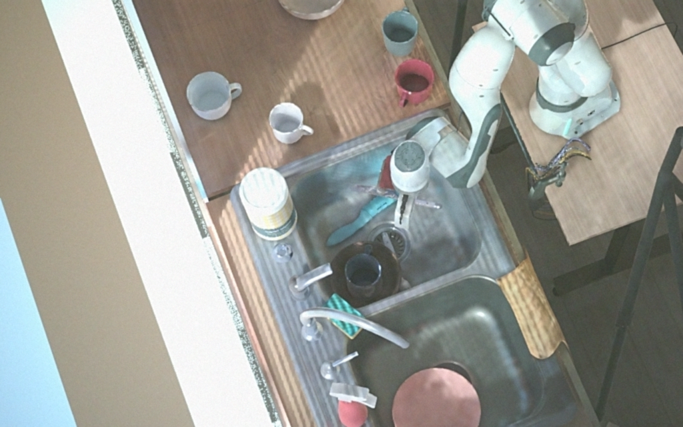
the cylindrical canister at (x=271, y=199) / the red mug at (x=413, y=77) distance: 0.54m
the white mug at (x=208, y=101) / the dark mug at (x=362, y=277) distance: 0.57m
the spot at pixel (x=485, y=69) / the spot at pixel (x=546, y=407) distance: 0.79m
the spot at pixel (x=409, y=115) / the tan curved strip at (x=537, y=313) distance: 0.58m
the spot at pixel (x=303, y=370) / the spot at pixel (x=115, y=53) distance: 1.65m
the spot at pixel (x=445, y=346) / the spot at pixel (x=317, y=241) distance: 0.41m
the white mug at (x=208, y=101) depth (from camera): 3.74m
